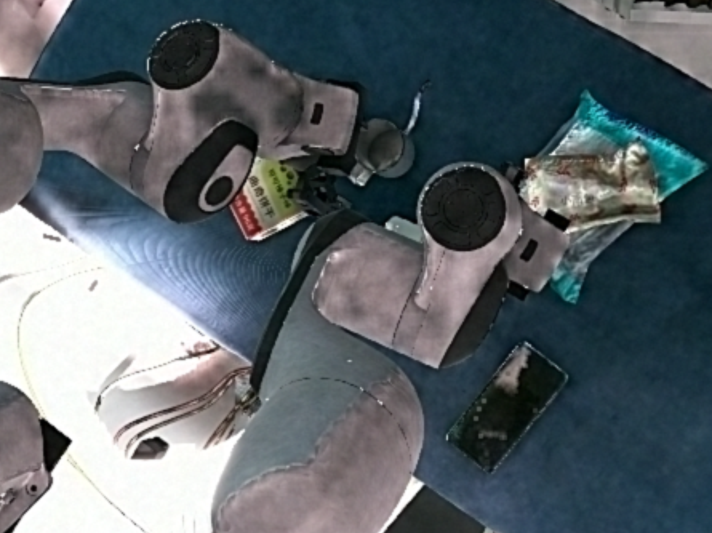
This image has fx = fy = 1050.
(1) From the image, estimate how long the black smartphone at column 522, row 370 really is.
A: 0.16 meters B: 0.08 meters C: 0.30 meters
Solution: A: 0.16 meters
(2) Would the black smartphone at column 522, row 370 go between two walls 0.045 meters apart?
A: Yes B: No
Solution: B: No
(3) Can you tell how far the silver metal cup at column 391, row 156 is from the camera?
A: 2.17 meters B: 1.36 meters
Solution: B: 1.36 meters
